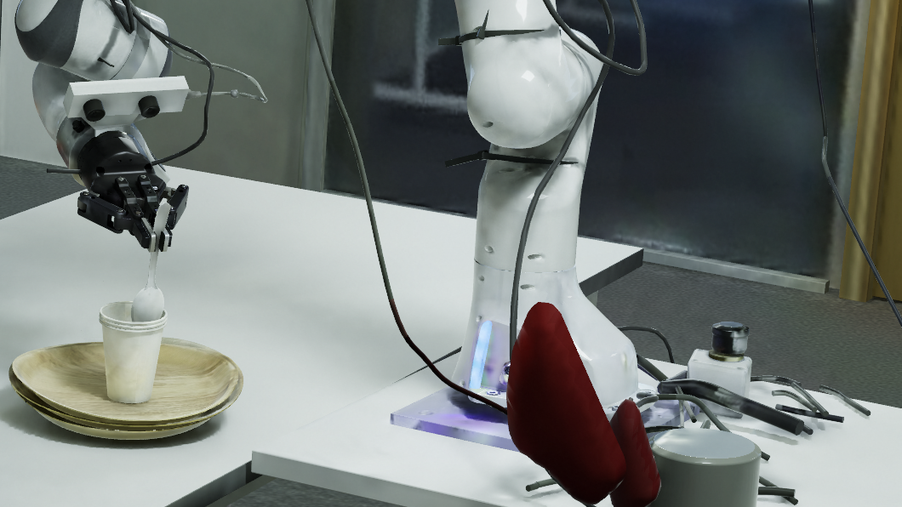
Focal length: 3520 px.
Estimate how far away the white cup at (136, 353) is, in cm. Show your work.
True span ≈ 6.0 cm
Edge pixels: (103, 347), (158, 358)
Span in pixels = sqrt((158 - 103)^2 + (358 - 347)^2) = 56 px
Distance = focal length * true span / span in pixels = 3520 * 6.0 / 56 = 377.1 cm
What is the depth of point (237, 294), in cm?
435.4
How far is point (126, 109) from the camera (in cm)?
381.1
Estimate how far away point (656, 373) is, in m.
3.95
